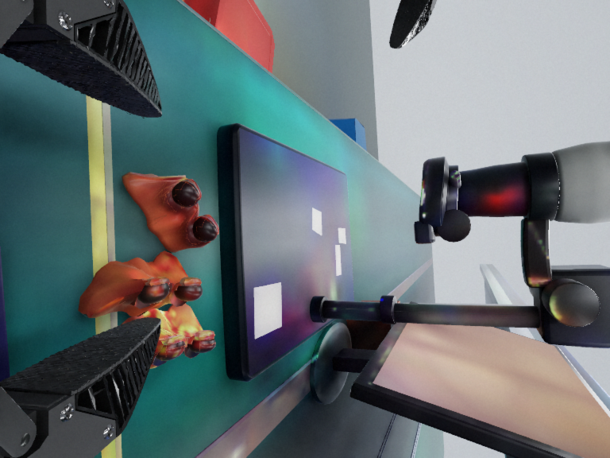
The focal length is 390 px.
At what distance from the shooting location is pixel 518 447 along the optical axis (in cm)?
33.9

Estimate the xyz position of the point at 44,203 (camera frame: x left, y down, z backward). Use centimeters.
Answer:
(14.8, -1.5, -21.9)

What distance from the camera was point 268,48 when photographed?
1079 millimetres

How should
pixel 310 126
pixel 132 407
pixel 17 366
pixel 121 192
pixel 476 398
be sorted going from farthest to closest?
pixel 310 126
pixel 476 398
pixel 121 192
pixel 17 366
pixel 132 407

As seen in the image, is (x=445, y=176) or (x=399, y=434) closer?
(x=445, y=176)

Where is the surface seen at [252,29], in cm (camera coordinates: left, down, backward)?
(13.5, -51.9, -100.3)

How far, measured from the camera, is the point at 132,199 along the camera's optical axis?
0.910ft

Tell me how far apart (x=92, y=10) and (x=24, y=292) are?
15.9cm

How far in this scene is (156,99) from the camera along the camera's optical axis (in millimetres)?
166

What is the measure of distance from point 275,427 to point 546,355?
455mm

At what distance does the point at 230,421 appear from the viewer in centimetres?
37.3

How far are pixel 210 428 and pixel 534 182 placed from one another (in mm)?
388

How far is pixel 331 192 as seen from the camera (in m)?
0.636

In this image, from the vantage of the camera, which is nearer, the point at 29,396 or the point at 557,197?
the point at 29,396

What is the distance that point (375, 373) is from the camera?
1.387ft

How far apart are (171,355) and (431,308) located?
32.3 centimetres

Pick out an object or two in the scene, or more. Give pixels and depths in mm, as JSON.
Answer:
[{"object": "dark rectangular slab", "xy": [308, 283], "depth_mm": 520}, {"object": "orange flared toy", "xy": [156, 196], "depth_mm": 278}]

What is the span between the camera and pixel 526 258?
0.409 m
